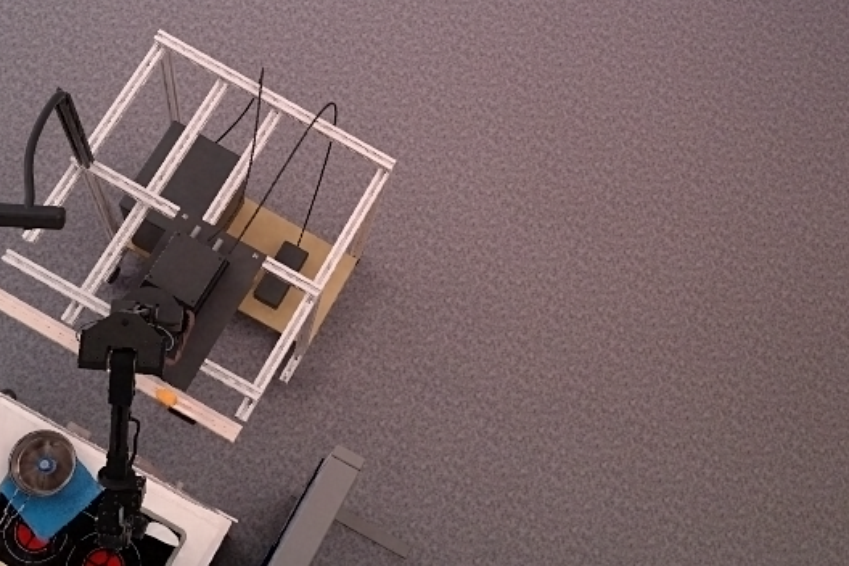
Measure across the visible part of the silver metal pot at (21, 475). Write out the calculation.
Actual span ≈ 8.1 cm
Edges: (10, 452), (41, 496)
Span in the image = √((41 − 10)² + (496 − 452)²) = 54 px
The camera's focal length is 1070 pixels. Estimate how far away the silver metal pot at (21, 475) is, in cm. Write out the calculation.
Depth = focal length × actual span ÷ span in the image = 1070 × 8.1 ÷ 54 = 160.5 cm
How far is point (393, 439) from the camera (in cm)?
234.6
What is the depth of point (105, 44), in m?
2.490
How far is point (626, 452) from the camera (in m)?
2.412
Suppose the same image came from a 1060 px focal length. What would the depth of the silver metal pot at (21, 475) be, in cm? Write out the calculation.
Depth = focal length × actual span ÷ span in the image = 1060 × 8.1 ÷ 54 = 159.0 cm
